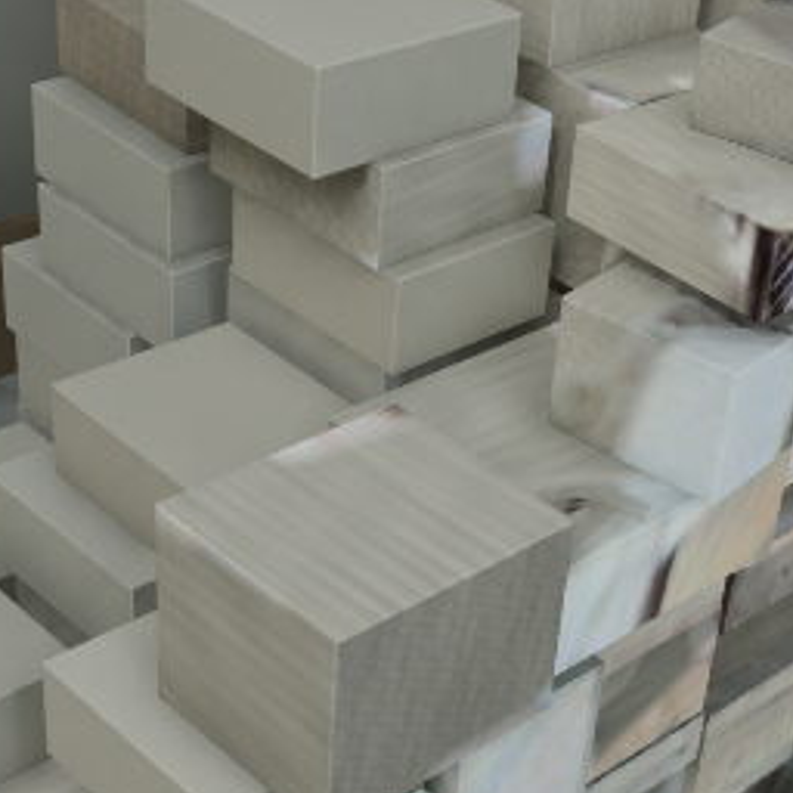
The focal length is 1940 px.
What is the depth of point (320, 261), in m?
0.758
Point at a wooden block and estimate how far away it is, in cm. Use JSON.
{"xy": [326, 642], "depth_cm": 57.8}
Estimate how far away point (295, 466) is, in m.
0.646
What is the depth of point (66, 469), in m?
0.775
